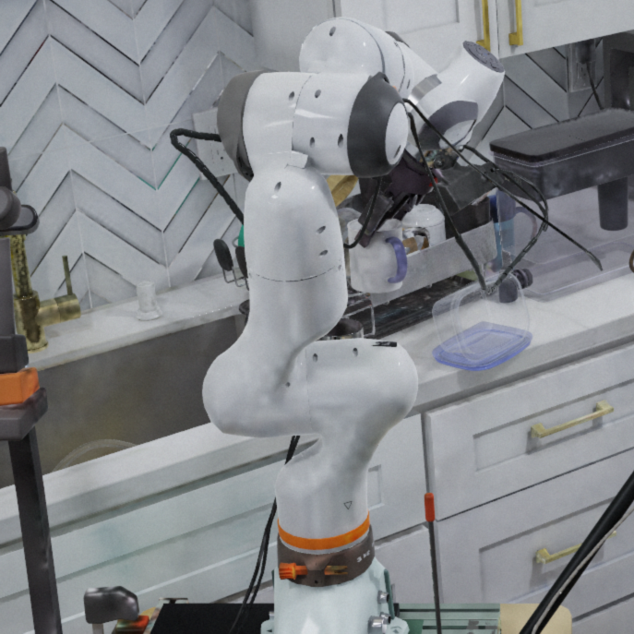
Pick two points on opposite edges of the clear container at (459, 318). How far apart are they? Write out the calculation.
Real size ≈ 15.2 cm
Opposite edges: (438, 339), (524, 298)
Size in the image = sqrt((524 - 438)^2 + (339 - 298)^2) = 95 px
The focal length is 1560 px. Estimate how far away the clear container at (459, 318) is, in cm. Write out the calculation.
Distance from the camera = focal length * real size / size in the image = 1560 * 15.2 / 95 = 249.6 cm
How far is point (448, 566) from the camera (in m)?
2.460
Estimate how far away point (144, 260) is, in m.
2.753
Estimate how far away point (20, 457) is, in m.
1.670
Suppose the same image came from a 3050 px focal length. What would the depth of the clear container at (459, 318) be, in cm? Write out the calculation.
Distance from the camera = focal length * real size / size in the image = 3050 * 15.2 / 95 = 488.0 cm
